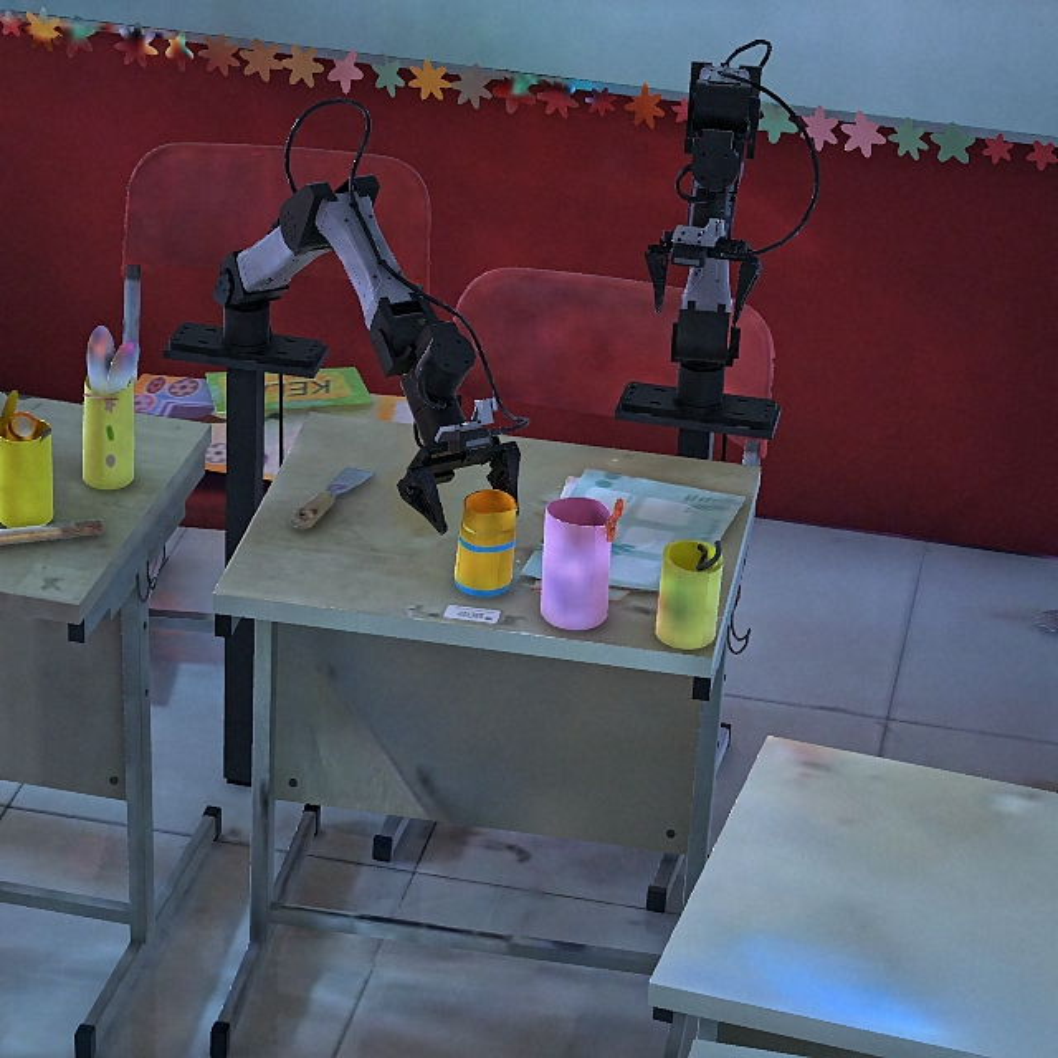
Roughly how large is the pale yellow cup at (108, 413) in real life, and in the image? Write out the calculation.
True size: about 19.8 cm
Edge pixels: (106, 489), (112, 337)
Size in pixels = sqrt((112 - 106)^2 + (489 - 337)^2) = 152 px
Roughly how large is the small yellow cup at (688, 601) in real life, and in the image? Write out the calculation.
True size: about 12.7 cm
Edge pixels: (684, 649), (694, 540)
Size in pixels = sqrt((694 - 684)^2 + (649 - 540)^2) = 109 px
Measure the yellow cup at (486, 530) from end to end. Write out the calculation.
True size: about 12.7 cm
Edge pixels: (481, 596), (490, 489)
Size in pixels = sqrt((490 - 481)^2 + (596 - 489)^2) = 107 px
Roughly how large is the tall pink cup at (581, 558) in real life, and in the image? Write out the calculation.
True size: about 15.4 cm
Edge pixels: (578, 629), (585, 497)
Size in pixels = sqrt((585 - 578)^2 + (629 - 497)^2) = 132 px
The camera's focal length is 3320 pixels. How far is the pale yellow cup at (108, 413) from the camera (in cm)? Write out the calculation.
Depth = focal length * true size / size in pixels = 3320 * 19.8 / 152 = 432.5 cm
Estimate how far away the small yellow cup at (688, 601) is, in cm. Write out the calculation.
Depth = focal length * true size / size in pixels = 3320 * 12.7 / 109 = 386.8 cm
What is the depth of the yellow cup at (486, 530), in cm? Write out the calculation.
Depth = focal length * true size / size in pixels = 3320 * 12.7 / 107 = 394.1 cm
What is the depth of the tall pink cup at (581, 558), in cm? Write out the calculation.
Depth = focal length * true size / size in pixels = 3320 * 15.4 / 132 = 387.3 cm
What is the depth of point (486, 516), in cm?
388.6
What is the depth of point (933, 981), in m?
3.31
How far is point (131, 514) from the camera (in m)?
4.09
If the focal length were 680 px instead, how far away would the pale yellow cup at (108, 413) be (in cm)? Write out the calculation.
Depth = focal length * true size / size in pixels = 680 * 19.8 / 152 = 88.6 cm
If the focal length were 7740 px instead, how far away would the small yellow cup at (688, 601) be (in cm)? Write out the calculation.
Depth = focal length * true size / size in pixels = 7740 * 12.7 / 109 = 901.8 cm
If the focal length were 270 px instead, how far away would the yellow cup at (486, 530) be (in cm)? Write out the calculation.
Depth = focal length * true size / size in pixels = 270 * 12.7 / 107 = 32.0 cm
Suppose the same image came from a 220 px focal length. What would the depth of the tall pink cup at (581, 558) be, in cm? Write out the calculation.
Depth = focal length * true size / size in pixels = 220 * 15.4 / 132 = 25.7 cm
